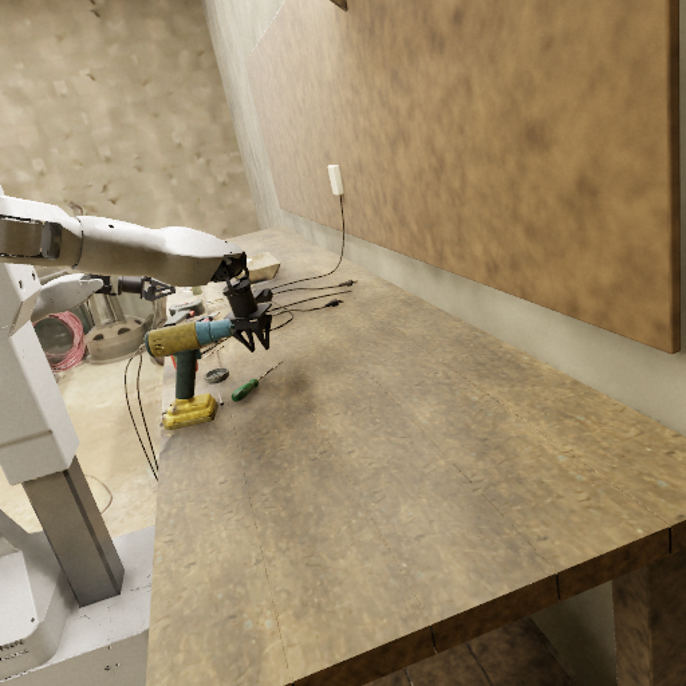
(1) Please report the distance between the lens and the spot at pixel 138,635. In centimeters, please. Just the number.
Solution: 154.3
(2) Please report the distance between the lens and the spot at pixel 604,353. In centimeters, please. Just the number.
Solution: 95.2
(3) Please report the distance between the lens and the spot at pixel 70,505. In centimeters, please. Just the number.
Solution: 158.8
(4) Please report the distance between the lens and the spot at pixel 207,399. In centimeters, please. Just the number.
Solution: 119.2
